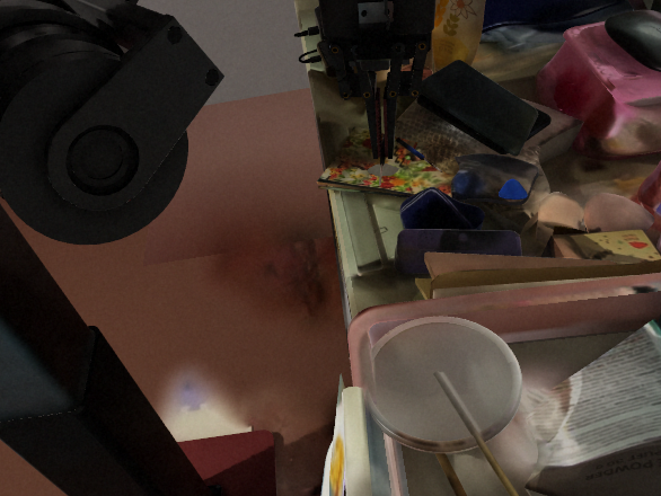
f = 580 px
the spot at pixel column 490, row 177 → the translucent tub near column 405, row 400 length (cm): 33.0
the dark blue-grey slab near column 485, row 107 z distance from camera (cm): 63.8
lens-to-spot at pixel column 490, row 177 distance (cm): 58.0
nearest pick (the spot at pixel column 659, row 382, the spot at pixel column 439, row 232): spot at pixel column 659, row 382
